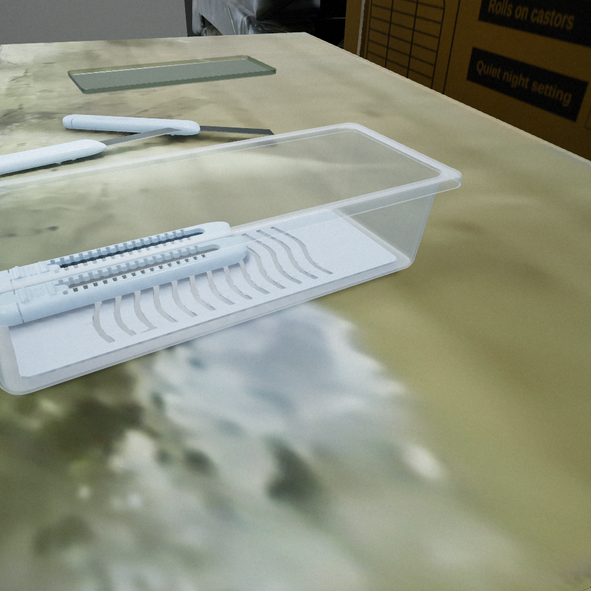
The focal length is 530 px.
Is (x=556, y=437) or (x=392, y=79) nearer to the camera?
(x=556, y=437)

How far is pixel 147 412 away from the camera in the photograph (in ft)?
0.811

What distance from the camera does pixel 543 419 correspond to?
0.249 m

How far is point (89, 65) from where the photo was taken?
0.823 meters

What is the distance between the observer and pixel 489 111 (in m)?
0.746

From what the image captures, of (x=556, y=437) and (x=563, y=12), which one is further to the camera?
(x=563, y=12)

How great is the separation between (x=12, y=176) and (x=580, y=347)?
1.518 feet

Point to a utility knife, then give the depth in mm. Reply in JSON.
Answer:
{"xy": [56, 150], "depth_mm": 484}

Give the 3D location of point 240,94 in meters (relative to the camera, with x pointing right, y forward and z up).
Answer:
(-0.073, 0.705, 0.268)

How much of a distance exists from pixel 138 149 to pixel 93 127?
0.077 metres

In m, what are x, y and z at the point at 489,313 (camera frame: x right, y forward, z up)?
(0.116, 0.316, -0.011)

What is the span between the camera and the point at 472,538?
20.0cm

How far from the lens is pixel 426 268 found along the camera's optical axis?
35.6 centimetres

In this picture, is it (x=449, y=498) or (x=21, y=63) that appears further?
(x=21, y=63)

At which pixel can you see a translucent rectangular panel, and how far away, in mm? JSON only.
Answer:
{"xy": [169, 73], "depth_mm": 783}

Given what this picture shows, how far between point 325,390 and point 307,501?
6.2 centimetres

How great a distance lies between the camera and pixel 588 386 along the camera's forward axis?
0.267 metres

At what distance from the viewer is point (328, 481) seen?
21.9cm

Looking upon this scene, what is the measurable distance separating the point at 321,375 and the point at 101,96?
572mm
